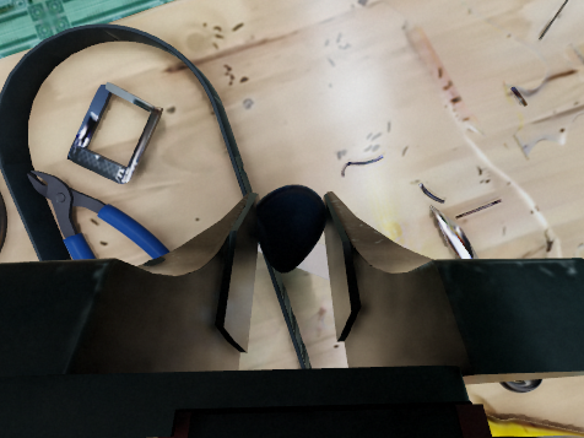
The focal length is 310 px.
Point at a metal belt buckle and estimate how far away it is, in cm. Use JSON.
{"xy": [88, 126], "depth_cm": 20.6}
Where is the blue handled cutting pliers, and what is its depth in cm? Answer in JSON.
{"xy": [59, 188], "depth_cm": 20.7}
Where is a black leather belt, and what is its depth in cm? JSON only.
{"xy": [32, 66], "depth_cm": 19.4}
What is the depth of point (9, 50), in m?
0.716
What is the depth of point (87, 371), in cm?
3.3
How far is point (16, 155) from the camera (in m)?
0.204
